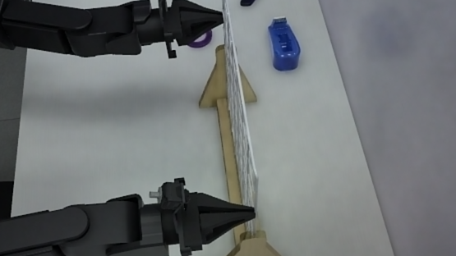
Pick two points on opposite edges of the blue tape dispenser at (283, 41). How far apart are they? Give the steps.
Actual size ≈ 12.4 cm
Opposite edges: (280, 17), (288, 70)
Size in the image = sqrt((288 - 280)^2 + (70 - 17)^2) = 54 px
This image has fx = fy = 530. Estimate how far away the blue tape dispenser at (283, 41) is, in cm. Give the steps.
Depth = focal length * actual size / size in the image = 530 * 12.4 / 54 = 121.7 cm
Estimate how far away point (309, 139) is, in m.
1.072
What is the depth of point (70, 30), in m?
0.859
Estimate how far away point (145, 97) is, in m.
1.155
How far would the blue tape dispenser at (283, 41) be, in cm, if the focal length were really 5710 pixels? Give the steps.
Depth = focal length * actual size / size in the image = 5710 * 12.4 / 54 = 1311.2 cm
